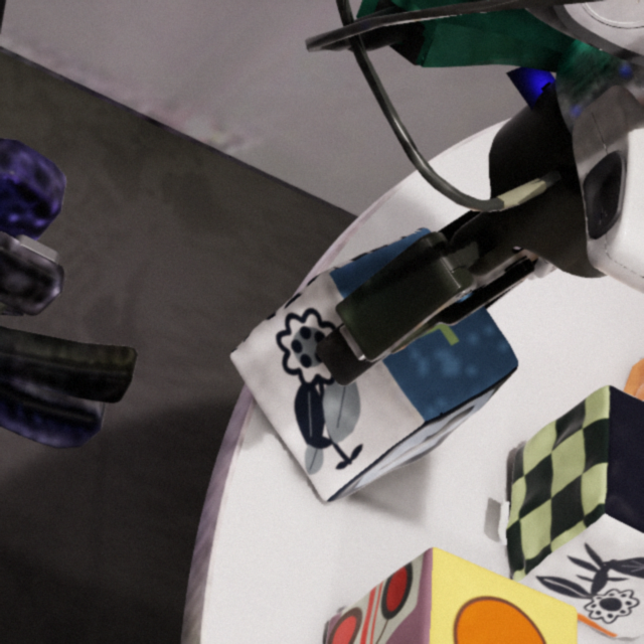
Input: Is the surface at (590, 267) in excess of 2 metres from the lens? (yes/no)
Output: no
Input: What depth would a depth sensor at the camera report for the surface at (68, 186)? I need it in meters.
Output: 2.14 metres
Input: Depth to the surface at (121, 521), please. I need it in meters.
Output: 2.01 metres
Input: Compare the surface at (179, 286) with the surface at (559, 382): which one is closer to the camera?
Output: the surface at (559, 382)
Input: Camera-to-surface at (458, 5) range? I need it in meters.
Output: 0.83 metres
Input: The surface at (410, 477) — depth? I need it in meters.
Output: 1.15 metres
